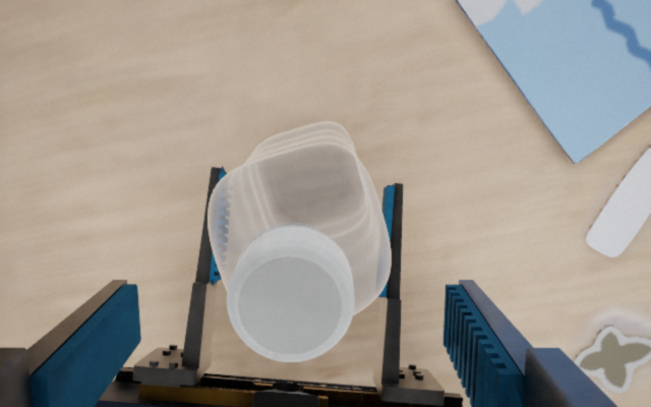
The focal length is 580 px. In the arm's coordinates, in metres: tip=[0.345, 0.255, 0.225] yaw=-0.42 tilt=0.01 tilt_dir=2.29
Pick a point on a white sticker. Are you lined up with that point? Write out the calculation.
White sticker: pixel (625, 224)
Going straight down, the gripper lands at: (313, 178)
Error right in the picture: about 0.196 m
Error up in the picture: about -0.030 m
Picture right, in the arm's axes = (cos(yaw), sin(yaw)) = (cos(-0.42), sin(-0.42)) = (0.913, -0.408)
Picture up, in the arm's axes = (-sin(yaw), cos(yaw)) = (0.408, 0.913)
Move = error right * picture right + error up * picture up = 0.196 * (0.913, -0.408) + (-0.030) * (0.408, 0.913) = (0.167, -0.107) m
Goal = tip + move = (0.345, 0.255) + (0.167, -0.107) = (0.512, 0.148) m
Length of the move = sqrt(0.167^2 + (-0.107)^2) = 0.198 m
Lined up (within 0.02 m)? 0.198 >= 0.02, so no
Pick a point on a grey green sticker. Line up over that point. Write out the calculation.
Grey green sticker: pixel (602, 362)
Going straight down, the gripper lands at: (313, 178)
Error right in the picture: about 0.191 m
Error up in the picture: about -0.124 m
Picture right, in the arm's axes = (cos(yaw), sin(yaw)) = (cos(-0.42), sin(-0.42)) = (0.913, -0.408)
Picture up, in the arm's axes = (-sin(yaw), cos(yaw)) = (0.408, 0.913)
Move = error right * picture right + error up * picture up = 0.191 * (0.913, -0.408) + (-0.124) * (0.408, 0.913) = (0.124, -0.191) m
Goal = tip + move = (0.345, 0.255) + (0.124, -0.191) = (0.469, 0.064) m
Length of the move = sqrt(0.124^2 + (-0.191)^2) = 0.228 m
Lined up to begin with (within 0.02 m)? 0.228 >= 0.02, so no
